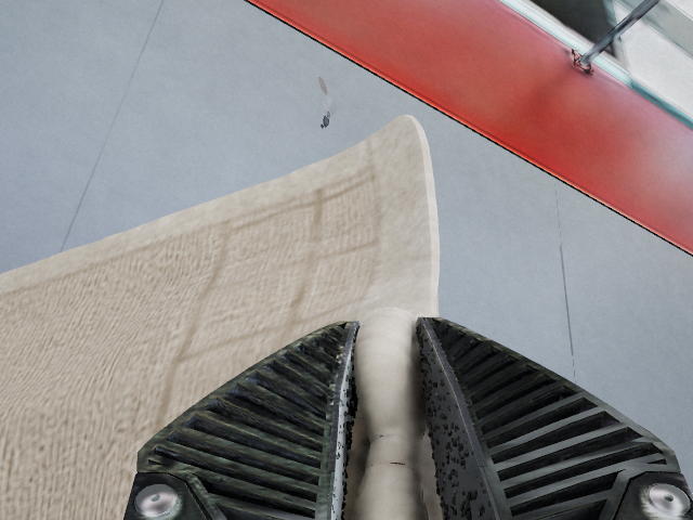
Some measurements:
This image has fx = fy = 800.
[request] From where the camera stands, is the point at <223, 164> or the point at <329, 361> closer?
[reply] the point at <329, 361>
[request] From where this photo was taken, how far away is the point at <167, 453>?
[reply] 11.0 cm
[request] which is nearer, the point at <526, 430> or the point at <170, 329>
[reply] the point at <526, 430>
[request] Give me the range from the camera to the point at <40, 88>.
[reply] 159.6 cm
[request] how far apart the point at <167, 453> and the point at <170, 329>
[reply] 10.4 cm
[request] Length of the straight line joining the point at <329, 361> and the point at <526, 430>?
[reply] 3.3 cm
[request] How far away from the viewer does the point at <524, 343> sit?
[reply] 202.9 cm
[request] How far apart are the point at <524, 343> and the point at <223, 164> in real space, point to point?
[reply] 87.7 cm
